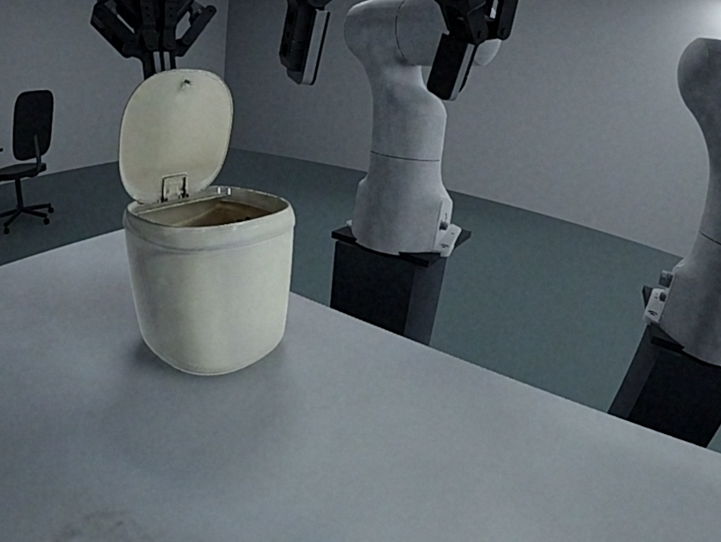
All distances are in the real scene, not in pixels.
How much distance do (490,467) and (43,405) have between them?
34.0cm

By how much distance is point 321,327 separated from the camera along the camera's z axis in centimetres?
42.7

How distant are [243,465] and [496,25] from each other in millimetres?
312

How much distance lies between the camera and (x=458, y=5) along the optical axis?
19.6cm

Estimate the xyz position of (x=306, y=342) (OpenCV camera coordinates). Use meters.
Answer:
(-0.051, 0.067, 0.398)

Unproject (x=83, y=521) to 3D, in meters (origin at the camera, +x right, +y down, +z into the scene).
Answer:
(-0.158, 0.148, 0.182)

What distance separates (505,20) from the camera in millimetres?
209

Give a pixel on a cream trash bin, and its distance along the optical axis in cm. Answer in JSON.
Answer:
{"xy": [214, 265], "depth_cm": 28.1}

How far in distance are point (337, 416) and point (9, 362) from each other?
30.1 cm

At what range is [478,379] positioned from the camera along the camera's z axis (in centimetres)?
37.0

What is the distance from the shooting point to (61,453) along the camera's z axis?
22.2 centimetres

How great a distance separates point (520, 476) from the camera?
0.264 metres

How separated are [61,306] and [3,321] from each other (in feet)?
0.233

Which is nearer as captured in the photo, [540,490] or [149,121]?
[540,490]

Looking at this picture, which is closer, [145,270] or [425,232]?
[145,270]

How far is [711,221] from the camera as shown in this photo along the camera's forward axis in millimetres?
406

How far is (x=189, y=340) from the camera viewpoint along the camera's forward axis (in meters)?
0.301

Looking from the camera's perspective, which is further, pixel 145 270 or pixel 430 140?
pixel 430 140
